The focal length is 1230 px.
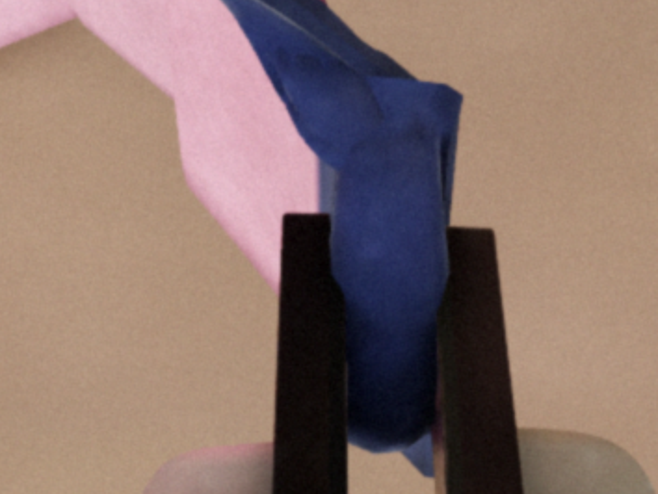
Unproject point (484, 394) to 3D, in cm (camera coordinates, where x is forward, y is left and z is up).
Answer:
(11.7, -1.5, -1.4)

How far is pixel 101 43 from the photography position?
0.335 meters

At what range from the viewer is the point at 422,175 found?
0.124 metres

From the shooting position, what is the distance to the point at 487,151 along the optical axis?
1.188 ft

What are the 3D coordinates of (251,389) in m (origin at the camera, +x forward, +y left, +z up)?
(0.441, 0.028, -0.051)

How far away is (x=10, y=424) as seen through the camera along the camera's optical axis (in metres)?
0.456

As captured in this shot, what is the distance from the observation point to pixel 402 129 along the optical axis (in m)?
0.126

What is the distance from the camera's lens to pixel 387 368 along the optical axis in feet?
0.412

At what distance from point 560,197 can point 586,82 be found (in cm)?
4.4

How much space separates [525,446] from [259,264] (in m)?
0.103

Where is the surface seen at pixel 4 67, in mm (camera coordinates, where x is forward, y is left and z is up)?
(341, 90, 50)

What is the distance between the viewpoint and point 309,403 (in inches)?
4.55

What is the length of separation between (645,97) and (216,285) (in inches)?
5.85

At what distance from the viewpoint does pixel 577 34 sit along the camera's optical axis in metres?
0.332

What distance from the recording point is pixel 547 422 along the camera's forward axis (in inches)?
17.92
